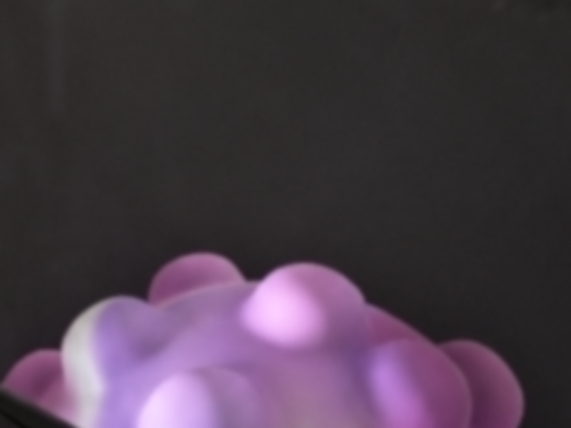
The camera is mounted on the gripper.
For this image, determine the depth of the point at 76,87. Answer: roughly 169 millimetres
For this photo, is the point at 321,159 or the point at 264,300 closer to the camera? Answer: the point at 264,300
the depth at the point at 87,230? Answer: roughly 164 millimetres
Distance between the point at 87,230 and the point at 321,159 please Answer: roughly 36 millimetres
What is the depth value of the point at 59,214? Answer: roughly 165 millimetres
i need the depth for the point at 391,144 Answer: roughly 166 millimetres
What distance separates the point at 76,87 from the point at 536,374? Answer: roughly 80 millimetres
